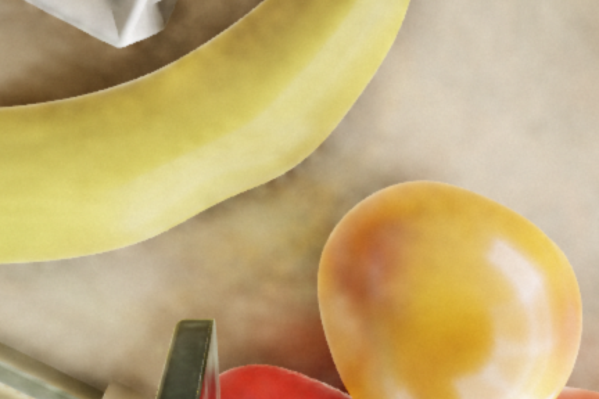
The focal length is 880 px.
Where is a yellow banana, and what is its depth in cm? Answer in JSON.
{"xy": [243, 122], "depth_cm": 18.9}
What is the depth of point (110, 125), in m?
0.19
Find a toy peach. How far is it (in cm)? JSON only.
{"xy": [495, 330], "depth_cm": 17.6}
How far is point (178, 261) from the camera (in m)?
0.23
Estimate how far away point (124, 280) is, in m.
0.24
